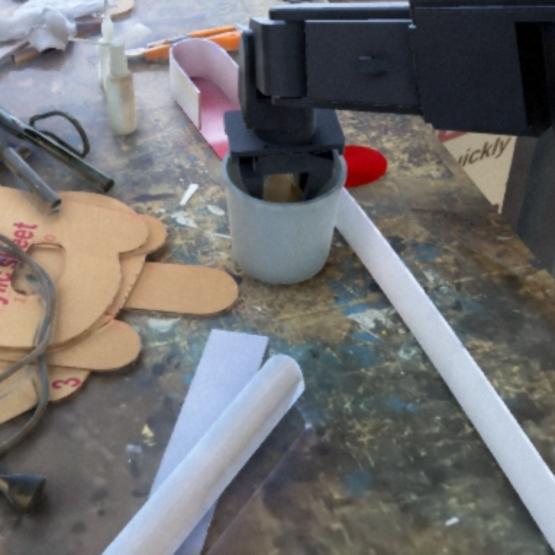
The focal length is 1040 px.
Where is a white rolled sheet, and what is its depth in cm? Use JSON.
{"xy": [177, 500], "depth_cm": 78.0}
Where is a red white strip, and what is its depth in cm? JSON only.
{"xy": [512, 441], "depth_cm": 80.7}
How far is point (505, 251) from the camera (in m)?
1.029
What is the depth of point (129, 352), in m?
0.947
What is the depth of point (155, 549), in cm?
75.7
